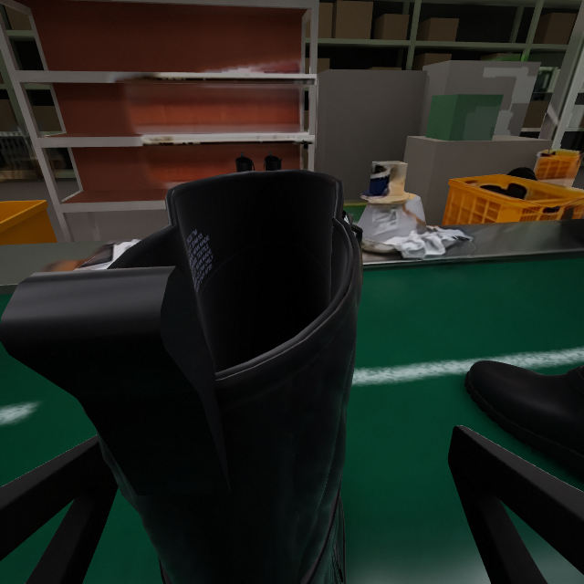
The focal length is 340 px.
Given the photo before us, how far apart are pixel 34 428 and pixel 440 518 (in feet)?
1.562

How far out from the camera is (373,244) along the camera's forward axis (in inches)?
34.83

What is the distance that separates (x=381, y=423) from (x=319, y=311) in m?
0.326

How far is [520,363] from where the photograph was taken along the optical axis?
1.728ft

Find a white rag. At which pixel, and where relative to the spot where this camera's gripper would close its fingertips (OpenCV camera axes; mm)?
[435, 241], offset (350, -169, 716)

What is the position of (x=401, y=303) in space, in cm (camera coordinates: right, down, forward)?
(22.3, 2.3, 68.7)

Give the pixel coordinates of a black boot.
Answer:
(208, 365)

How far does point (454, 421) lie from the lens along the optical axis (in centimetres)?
43.1

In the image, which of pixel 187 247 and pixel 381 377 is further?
pixel 381 377

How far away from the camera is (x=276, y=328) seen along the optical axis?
0.652 feet

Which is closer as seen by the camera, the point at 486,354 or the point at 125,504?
the point at 125,504

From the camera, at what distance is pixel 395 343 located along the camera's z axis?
0.571m

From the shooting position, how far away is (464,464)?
0.094m

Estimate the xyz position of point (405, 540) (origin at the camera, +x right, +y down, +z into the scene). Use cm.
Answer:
(10.5, 23.0, 31.2)

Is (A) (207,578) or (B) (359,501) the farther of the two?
(B) (359,501)

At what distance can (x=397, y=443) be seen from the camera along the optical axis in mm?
401

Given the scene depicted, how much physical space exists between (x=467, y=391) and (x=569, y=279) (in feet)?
1.750

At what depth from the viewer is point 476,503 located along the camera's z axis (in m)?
0.088

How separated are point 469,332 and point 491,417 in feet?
0.658
